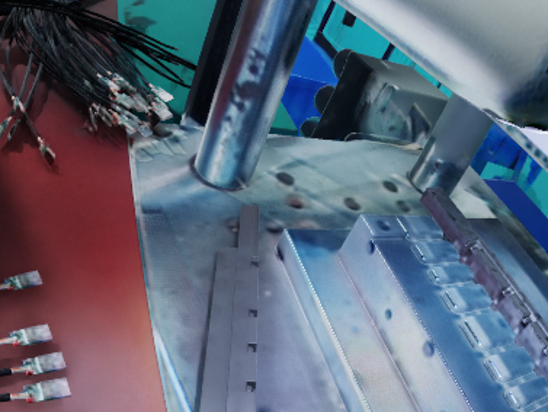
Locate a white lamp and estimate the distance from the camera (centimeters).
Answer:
[531,42], 3.8 centimeters

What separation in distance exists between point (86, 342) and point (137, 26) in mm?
542

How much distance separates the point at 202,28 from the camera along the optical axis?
0.69 meters

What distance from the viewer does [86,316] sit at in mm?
204

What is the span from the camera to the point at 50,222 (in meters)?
0.24

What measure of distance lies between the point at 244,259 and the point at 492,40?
0.21m

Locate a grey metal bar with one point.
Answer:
[230,342]

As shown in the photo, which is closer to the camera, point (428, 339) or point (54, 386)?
point (54, 386)

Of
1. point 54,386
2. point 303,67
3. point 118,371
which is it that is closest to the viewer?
point 54,386

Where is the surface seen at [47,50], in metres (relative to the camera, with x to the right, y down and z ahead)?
(-0.179, -0.120, 0.328)

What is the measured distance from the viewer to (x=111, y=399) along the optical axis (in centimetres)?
17.8

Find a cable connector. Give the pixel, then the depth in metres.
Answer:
(57, 364), 0.177 metres

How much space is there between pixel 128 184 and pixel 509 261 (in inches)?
9.63

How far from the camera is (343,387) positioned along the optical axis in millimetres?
219

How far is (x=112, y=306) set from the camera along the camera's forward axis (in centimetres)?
21.4

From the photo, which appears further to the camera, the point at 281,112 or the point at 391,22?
the point at 281,112

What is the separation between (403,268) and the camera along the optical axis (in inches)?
9.38

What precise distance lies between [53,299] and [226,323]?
0.08 m

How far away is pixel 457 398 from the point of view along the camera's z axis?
0.19 m

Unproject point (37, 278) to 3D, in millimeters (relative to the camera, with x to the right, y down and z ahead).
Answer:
(-113, 37, 206)
